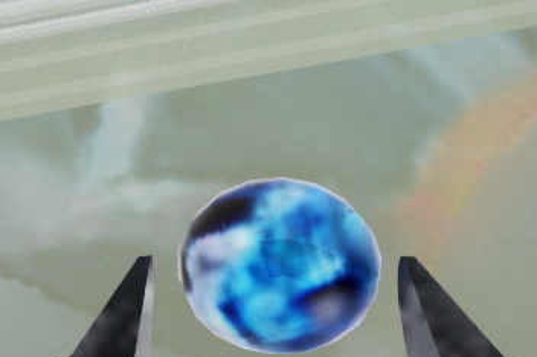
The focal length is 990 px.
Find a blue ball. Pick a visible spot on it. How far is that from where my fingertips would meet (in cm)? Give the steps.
Where the fingertips would meet: at (276, 276), depth ≈ 14.1 cm
Blue ball: at (250, 273), depth ≈ 13.3 cm
Forward = object depth − fingertip depth = 13.3 − 14.1 = -0.8 cm
Right of the fingertips ≈ -0.4 cm
Down from the fingertips ≈ -0.1 cm
Total distance = √(forward² + right² + down²) = √((-0.8)² + (-0.4)² + (-0.1)²) = 0.9 cm
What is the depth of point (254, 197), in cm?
13.5
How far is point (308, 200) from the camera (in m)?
0.14
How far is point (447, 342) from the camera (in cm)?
11.4
